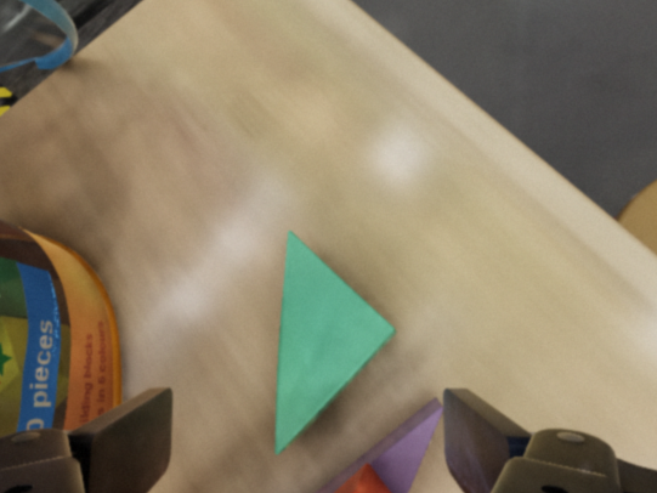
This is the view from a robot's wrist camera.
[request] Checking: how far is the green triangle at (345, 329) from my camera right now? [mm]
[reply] 181mm.
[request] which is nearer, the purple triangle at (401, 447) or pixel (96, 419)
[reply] Pixel (96, 419).
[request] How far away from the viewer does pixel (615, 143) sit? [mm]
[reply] 1179mm.
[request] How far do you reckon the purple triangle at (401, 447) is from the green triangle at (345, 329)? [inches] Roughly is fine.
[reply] 2in.
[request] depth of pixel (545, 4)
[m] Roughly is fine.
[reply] 1.34m.
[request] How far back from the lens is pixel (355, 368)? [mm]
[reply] 176mm.
